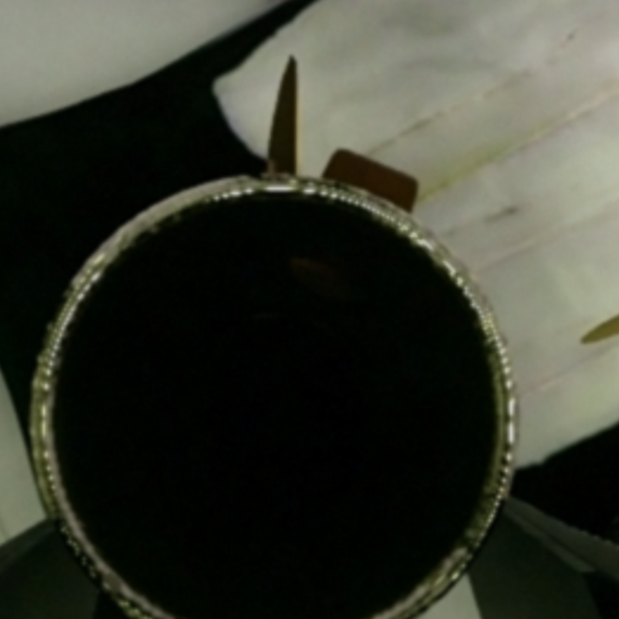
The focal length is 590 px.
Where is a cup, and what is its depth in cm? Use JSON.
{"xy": [126, 333], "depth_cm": 12.0}
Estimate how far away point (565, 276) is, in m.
0.178
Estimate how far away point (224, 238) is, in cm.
11.3
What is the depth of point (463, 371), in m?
0.108
